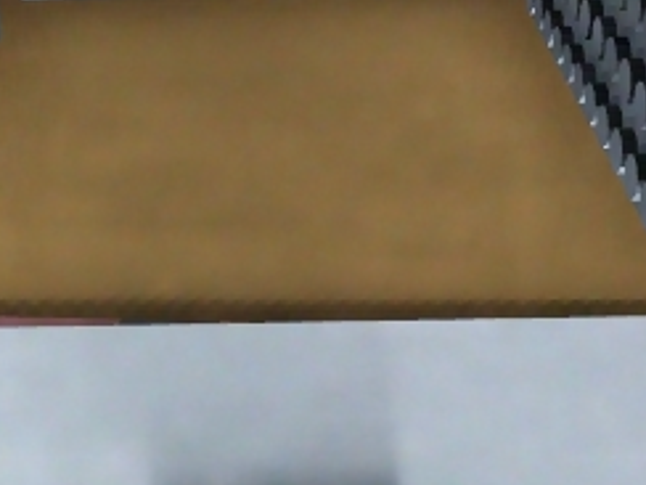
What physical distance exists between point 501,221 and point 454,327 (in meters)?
0.012

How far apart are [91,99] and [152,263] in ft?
0.060

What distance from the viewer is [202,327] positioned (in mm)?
126

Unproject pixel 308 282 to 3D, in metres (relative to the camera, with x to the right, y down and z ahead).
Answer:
(-0.001, 0.004, 0.128)

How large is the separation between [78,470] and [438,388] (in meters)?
0.036

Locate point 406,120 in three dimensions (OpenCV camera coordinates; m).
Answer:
(0.008, -0.012, 0.132)

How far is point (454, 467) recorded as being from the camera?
12.7 cm

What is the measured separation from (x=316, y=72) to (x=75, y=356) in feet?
0.123

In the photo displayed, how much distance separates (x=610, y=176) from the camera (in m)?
0.131

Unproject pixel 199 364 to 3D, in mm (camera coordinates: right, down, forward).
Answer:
(-12, 12, 126)

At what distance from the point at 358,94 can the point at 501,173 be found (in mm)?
16

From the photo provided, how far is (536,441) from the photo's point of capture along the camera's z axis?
0.127 meters

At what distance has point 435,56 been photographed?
133 millimetres

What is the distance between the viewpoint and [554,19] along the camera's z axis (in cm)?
11.2

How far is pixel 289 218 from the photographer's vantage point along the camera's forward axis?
0.425 ft

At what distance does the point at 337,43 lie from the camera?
0.133 m

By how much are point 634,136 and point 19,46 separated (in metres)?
0.068

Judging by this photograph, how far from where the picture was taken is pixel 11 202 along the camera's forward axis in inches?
5.09
